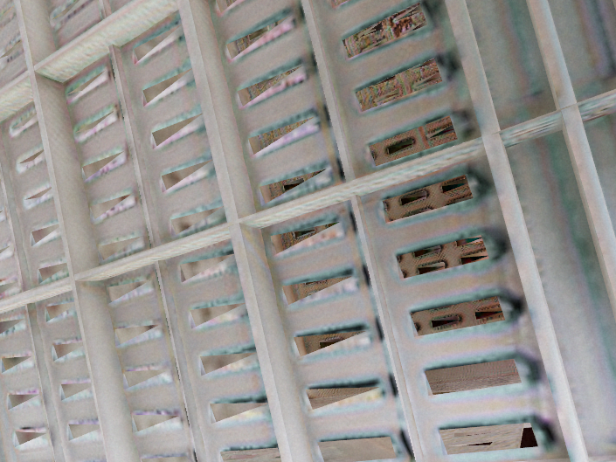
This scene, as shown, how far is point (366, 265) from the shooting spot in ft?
0.494

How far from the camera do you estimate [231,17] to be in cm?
17.2

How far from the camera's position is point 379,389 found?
5.81 inches

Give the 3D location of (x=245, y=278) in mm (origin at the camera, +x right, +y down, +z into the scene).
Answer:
(-19, 14, 154)

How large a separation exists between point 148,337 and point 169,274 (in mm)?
26

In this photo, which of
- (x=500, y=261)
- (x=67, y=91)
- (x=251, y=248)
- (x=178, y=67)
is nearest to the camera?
(x=500, y=261)

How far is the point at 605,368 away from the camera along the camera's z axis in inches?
4.93

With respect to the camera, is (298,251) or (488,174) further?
(298,251)

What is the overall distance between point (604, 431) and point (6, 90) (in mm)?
231

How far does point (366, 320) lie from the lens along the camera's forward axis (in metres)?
0.150

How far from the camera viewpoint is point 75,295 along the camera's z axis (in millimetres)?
184

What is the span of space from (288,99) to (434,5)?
0.156 ft

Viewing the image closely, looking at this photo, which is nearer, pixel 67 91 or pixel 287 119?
pixel 287 119

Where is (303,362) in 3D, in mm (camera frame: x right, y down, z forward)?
(-1, 41, 158)

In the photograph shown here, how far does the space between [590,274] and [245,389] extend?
0.347ft

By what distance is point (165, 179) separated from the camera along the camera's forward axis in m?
0.394

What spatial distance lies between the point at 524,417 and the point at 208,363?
283mm

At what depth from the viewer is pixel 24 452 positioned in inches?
8.49

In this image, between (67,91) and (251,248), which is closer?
(251,248)

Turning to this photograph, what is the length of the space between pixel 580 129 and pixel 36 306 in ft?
0.680

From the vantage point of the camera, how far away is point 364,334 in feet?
0.492

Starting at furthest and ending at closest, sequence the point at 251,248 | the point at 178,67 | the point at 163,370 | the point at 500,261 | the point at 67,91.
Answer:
1. the point at 163,370
2. the point at 67,91
3. the point at 178,67
4. the point at 251,248
5. the point at 500,261

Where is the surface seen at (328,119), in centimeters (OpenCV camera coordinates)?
(0.6, -3.3, 15.7)
